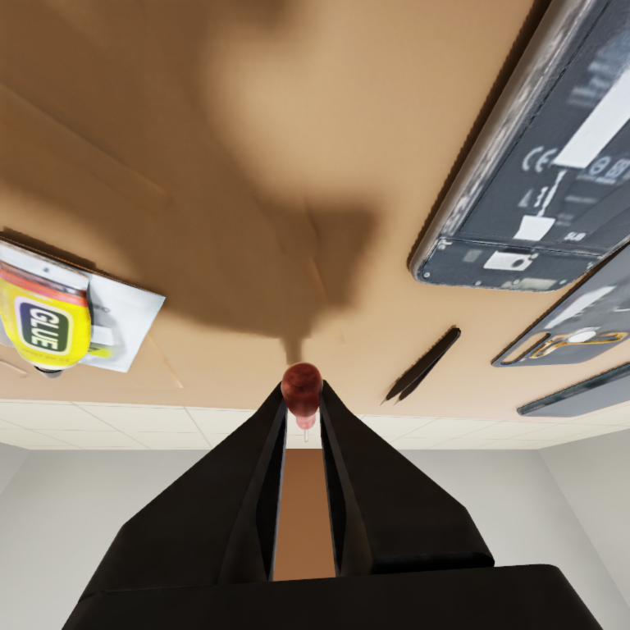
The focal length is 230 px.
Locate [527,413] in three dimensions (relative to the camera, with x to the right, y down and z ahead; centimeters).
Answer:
(23.0, 10.6, 24.4)

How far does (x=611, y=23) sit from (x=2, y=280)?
0.193 m

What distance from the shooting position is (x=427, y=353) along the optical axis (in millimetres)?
155

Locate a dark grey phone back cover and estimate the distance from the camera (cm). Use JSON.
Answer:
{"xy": [583, 317], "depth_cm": 12.7}

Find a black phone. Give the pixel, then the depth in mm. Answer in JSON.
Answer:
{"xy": [616, 392], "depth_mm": 203}

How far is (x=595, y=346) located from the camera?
0.151 metres

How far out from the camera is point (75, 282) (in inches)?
3.56

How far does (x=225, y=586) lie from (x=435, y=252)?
0.325 ft

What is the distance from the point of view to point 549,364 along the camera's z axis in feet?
0.556

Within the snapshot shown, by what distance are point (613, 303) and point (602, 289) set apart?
0.018 m

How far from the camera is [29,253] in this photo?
81 millimetres

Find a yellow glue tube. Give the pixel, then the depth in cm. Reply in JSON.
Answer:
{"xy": [40, 299], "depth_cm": 9.5}

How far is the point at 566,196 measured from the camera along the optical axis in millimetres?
70

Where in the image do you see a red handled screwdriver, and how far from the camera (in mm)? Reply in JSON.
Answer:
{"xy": [308, 383], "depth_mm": 83}

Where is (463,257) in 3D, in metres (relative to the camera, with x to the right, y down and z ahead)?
(0.057, -0.022, 0.087)

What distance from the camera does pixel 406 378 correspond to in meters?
0.176

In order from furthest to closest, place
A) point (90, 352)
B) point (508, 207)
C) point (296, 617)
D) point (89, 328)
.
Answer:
1. point (90, 352)
2. point (89, 328)
3. point (508, 207)
4. point (296, 617)

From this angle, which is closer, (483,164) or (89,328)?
(483,164)

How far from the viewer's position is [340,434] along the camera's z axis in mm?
63

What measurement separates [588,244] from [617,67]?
0.056 m

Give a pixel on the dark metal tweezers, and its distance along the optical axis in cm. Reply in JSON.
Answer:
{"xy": [421, 372], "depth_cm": 16.0}

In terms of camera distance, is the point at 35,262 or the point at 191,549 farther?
the point at 35,262
